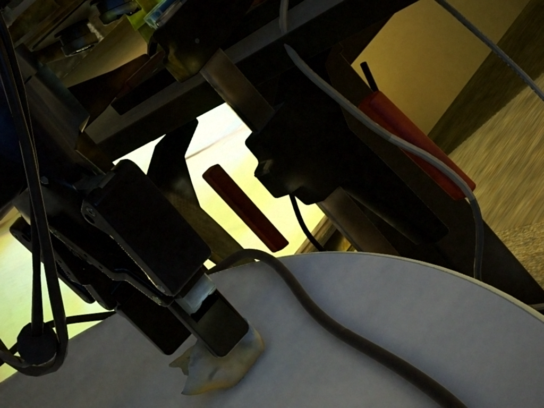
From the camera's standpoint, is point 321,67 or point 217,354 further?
point 321,67

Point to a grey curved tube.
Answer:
[477,275]

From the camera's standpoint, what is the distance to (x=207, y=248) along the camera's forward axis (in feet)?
1.701

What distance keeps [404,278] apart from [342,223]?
0.186 metres

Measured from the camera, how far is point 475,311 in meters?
0.453

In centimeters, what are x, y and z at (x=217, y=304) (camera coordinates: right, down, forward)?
(-2.6, 4.7, 54.8)

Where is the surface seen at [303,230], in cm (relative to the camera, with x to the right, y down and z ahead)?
(3.4, 2.9, 125.5)

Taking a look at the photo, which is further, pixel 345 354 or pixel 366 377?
pixel 345 354

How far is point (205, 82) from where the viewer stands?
737 millimetres

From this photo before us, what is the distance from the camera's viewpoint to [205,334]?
21.41 inches

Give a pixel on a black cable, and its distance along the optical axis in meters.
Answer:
(400, 367), 0.445 meters

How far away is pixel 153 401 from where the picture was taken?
647 mm

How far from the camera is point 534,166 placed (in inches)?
97.62

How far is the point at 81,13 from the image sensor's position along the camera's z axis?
567mm

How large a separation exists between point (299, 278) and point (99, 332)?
0.274 meters

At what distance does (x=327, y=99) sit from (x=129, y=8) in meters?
0.201

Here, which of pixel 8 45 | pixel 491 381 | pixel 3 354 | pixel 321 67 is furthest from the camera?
pixel 321 67

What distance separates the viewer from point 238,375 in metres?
0.572

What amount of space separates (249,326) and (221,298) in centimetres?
2.8
